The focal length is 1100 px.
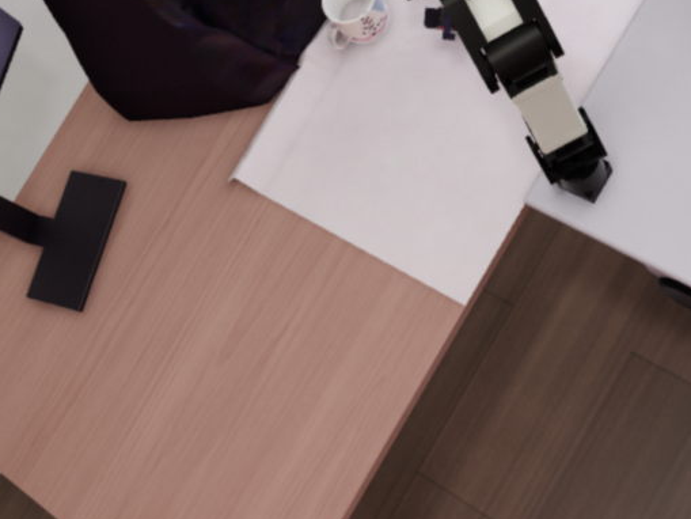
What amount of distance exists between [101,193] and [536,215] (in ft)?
3.100

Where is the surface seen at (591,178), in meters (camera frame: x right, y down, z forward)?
(0.315, -0.103, 1.412)

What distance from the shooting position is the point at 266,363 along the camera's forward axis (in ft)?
5.235

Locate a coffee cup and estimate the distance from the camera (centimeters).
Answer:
(378,21), 163.8 centimeters

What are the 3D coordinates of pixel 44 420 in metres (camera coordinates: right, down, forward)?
(-0.465, 0.248, 1.708)

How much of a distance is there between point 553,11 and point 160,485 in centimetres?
88.7

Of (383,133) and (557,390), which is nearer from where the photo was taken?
(383,133)

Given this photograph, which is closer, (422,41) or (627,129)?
(627,129)

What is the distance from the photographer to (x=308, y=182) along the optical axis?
1.649 meters

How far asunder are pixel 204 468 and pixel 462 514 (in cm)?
76.0

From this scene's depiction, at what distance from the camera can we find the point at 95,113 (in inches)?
72.32

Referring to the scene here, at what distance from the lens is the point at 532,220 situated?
229.0 centimetres

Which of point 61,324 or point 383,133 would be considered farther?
point 61,324

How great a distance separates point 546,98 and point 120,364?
2.660 feet

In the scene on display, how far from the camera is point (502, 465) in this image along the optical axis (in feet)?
7.137

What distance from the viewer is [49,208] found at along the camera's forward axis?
5.963 ft

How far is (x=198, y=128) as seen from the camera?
5.749ft

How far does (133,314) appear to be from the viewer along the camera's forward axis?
170.1 cm
